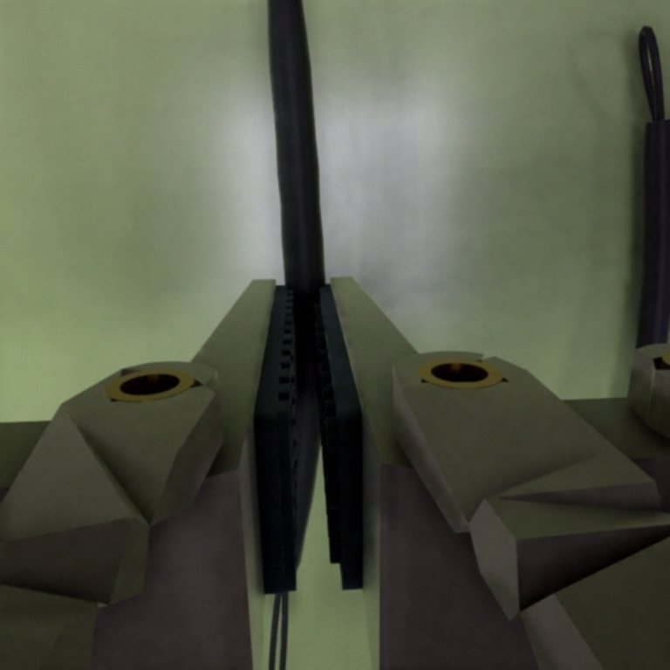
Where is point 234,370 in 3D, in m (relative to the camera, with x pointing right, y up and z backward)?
(-0.010, -0.004, -0.059)

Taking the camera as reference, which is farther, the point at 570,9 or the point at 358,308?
the point at 570,9

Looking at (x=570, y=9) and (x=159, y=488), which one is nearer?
(x=159, y=488)

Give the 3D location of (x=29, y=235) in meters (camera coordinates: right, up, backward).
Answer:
(-0.066, 0.021, -0.127)

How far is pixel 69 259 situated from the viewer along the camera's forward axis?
0.425 feet

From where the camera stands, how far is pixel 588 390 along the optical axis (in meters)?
0.15

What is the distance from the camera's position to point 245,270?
13.2cm

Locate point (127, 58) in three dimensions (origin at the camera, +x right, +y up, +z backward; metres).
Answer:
(-0.042, 0.056, -0.118)

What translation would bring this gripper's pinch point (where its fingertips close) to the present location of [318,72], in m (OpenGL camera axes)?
(0.002, 0.055, -0.018)

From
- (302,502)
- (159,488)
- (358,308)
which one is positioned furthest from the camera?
(302,502)

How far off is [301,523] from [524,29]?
10.8 cm

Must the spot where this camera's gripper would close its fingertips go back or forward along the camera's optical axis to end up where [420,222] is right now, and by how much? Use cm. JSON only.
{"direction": "forward", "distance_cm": 2.8}

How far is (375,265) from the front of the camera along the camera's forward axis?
0.13 metres

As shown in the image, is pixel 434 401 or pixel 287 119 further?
pixel 287 119

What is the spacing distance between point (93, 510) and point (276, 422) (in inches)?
0.95

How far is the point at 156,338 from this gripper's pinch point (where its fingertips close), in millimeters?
49

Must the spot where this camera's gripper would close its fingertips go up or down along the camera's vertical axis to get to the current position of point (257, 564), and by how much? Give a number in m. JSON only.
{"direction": "down", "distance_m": 0.019}

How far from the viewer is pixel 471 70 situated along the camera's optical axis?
0.12 metres

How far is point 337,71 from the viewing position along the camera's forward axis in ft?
0.40

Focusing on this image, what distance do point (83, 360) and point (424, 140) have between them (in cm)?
9.1

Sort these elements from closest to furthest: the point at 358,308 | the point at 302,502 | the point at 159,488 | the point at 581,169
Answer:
the point at 159,488 < the point at 358,308 < the point at 302,502 < the point at 581,169

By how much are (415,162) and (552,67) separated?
34mm

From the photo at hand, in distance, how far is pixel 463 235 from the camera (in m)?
0.13

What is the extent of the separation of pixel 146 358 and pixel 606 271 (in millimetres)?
109

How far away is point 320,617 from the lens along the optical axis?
0.530 feet

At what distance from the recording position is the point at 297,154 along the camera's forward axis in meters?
0.09

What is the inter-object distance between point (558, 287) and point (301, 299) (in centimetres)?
7.0
